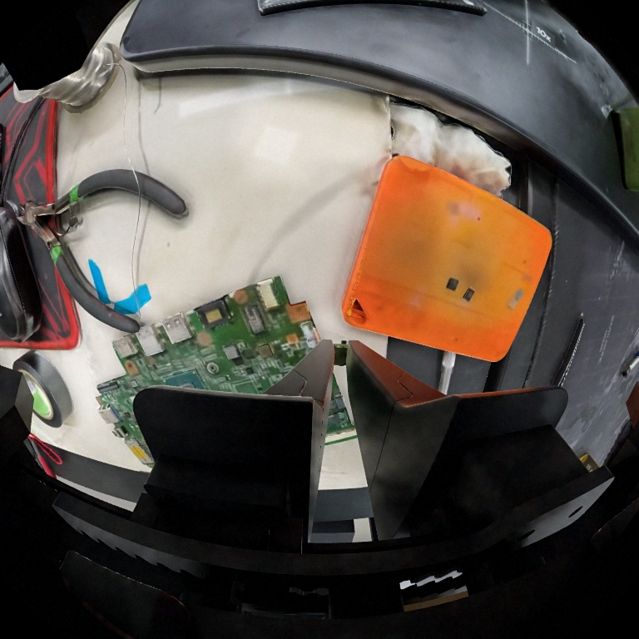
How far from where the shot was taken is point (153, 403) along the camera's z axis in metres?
0.036

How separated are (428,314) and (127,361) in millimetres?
174

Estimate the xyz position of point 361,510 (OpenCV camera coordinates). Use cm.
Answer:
(4.0, 18.2, 22.4)

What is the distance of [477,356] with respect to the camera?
0.138m

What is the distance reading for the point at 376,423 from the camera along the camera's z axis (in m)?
0.070

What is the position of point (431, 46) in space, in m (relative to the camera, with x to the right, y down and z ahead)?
(0.046, -0.112, 0.070)

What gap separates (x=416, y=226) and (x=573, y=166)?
0.097 m

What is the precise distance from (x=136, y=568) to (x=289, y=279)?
0.398ft

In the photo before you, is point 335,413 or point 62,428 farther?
point 62,428

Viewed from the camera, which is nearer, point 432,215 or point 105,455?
point 432,215

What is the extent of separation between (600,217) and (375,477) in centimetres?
20.6

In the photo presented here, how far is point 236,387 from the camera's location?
15.0 cm

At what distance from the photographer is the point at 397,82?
82mm

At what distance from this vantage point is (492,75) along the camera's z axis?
0.239 ft

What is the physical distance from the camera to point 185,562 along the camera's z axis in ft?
0.077

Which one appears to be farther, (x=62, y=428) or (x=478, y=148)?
(x=62, y=428)

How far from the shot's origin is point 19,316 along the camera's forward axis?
10.5 cm

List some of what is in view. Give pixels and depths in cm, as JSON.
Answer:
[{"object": "black green pliers", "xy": [101, 178], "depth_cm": 9.6}]
